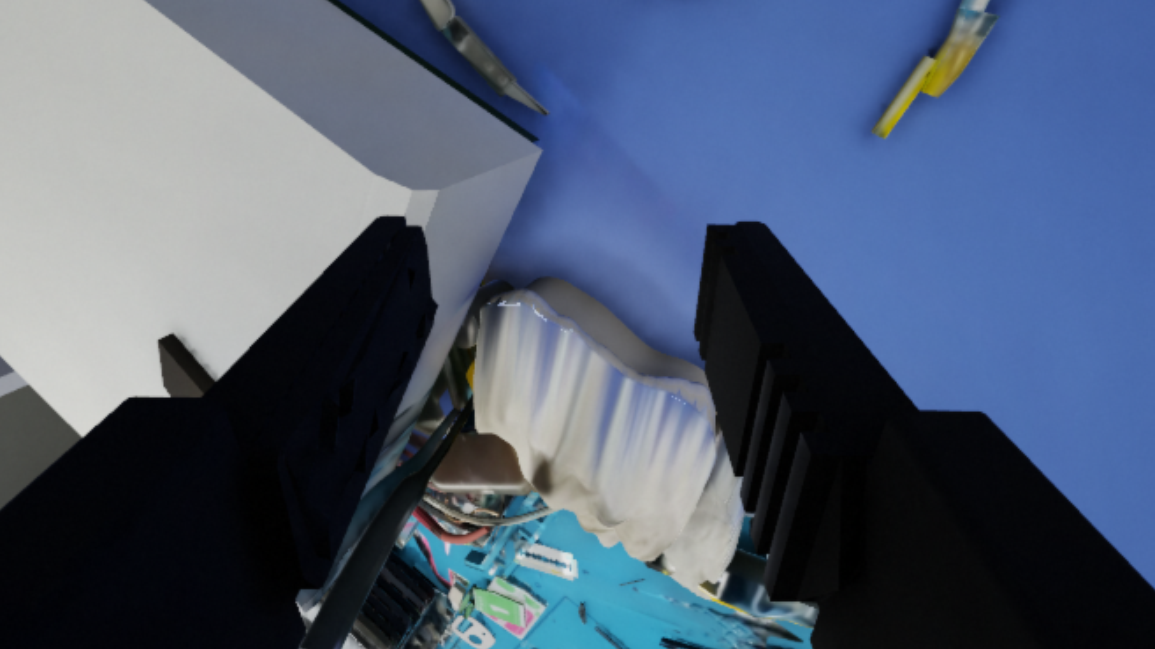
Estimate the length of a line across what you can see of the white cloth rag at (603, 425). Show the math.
Real span ≈ 14.0 cm
Opposite edges: (476, 341), (743, 517)
Apparent span = sqrt((743 - 476)^2 + (517 - 341)^2) = 320 px
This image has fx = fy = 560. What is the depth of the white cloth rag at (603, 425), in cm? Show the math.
Depth = focal length * real span / apparent span = 560 * 14.0 / 320 = 24.5 cm
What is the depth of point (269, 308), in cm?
18.0
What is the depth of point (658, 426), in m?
0.231
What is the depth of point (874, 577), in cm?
3.6
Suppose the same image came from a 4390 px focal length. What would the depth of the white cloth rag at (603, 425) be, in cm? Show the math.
Depth = focal length * real span / apparent span = 4390 * 14.0 / 320 = 192.1 cm
